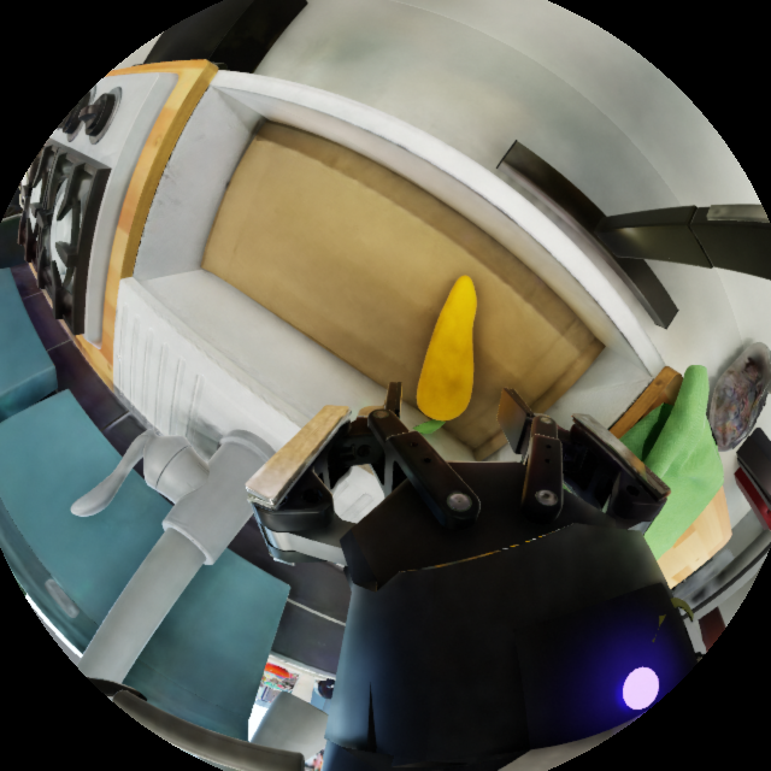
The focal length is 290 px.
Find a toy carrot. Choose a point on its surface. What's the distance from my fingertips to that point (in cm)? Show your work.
Where the fingertips would meet: pixel (451, 396), depth ≈ 16.7 cm
Toy carrot: pixel (452, 336), depth ≈ 18.0 cm
Forward = object depth − fingertip depth = 18.0 − 16.7 = 1.3 cm
Right of the fingertips ≈ 0.4 cm
Down from the fingertips ≈ -3.8 cm
Straight-line distance = √(forward² + right² + down²) = √(1.3² + 0.4² + (-3.8)²) = 4.0 cm
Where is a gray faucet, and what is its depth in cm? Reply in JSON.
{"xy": [143, 587], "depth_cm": 7.0}
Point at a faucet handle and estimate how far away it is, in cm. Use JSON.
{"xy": [156, 455], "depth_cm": 11.4}
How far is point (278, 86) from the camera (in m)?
0.09
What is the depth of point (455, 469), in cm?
9.0
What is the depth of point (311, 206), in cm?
17.7
